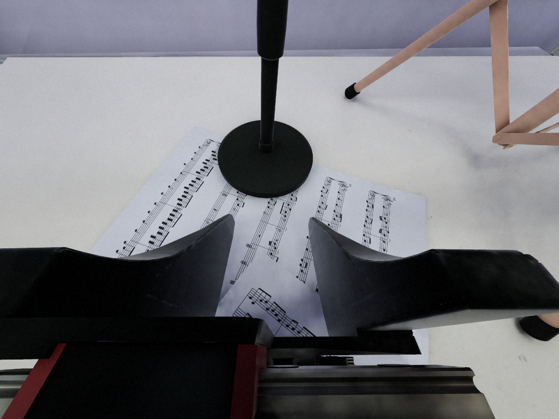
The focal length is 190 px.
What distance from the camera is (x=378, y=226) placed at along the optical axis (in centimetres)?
20.3

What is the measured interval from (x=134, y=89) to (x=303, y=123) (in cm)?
25.1

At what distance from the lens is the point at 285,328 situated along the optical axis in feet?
0.497

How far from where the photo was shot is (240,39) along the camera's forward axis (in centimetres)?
34.2

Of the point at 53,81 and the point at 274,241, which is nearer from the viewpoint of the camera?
the point at 274,241

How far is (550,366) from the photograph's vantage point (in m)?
0.158

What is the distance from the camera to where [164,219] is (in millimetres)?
187

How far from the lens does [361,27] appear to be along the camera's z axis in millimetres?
365

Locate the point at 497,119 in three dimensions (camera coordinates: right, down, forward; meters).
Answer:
(0.258, -0.107, 0.224)

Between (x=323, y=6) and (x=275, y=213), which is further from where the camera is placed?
(x=323, y=6)

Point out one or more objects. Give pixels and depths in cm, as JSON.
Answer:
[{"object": "black microphone stand", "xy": [271, 153], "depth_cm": 21.4}, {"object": "pink stand", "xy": [510, 136], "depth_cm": 20.8}]

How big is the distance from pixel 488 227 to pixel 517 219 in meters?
0.045

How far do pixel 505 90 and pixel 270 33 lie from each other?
0.267m

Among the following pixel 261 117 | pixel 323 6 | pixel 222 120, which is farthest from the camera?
pixel 323 6

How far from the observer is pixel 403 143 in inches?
10.63

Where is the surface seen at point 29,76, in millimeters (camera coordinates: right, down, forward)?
(-355, -189, 270)

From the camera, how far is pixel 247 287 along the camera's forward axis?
0.162 m

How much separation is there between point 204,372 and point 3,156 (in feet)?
1.158
